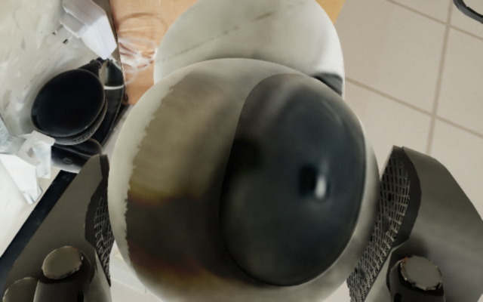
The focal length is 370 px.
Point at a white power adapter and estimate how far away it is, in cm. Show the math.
Location: (100, 38)
Endpoints: (62, 16), (113, 36)
Size in pixels = √((113 − 62)² + (36 − 16)²) = 55 px
True size ≈ 6.9 cm
Depth = focal length × true size ÷ size in pixels = 370 × 6.9 ÷ 55 = 46.4 cm
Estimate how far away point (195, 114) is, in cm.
8.2
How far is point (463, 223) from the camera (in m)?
0.08
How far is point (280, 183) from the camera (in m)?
0.08
